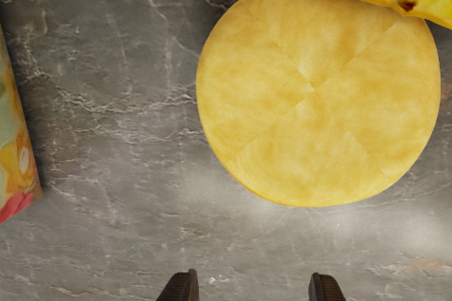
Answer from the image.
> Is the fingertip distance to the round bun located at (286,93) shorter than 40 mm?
No.
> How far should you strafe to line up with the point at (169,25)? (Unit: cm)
Left 4.5 cm.
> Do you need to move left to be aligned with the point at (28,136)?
Yes.
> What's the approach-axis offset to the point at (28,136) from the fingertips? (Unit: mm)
128 mm.
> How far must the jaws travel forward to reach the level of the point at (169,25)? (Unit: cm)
13.1 cm.
